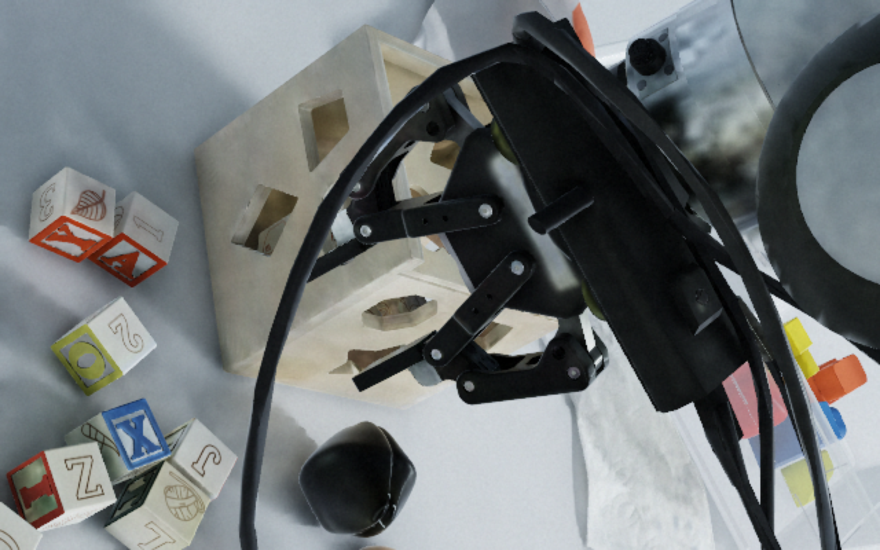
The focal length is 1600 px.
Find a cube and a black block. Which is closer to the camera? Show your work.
Cube: at (83, 487), depth ≈ 70.5 cm
Black block: at (373, 491), depth ≈ 82.3 cm
Depths: 70.5 < 82.3
Closer: cube
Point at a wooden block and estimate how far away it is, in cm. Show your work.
Location: (77, 206)
Edge pixels: (56, 254), (89, 177)
Size in the image = sqrt((89 - 56)^2 + (254 - 177)^2) = 84 px
Physical size ≈ 4.2 cm
Depth = focal length * physical size / size in the image = 1600 * 4.2 / 84 = 80.0 cm
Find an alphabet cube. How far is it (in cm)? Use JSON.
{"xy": [149, 503], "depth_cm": 72.9}
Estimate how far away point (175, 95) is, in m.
0.916
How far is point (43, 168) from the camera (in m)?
0.815
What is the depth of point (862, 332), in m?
0.444
